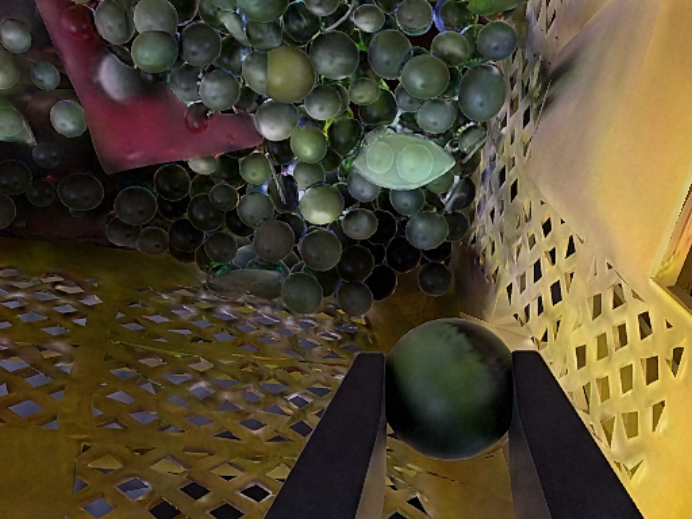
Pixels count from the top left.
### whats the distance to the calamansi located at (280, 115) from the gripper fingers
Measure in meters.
0.294 m

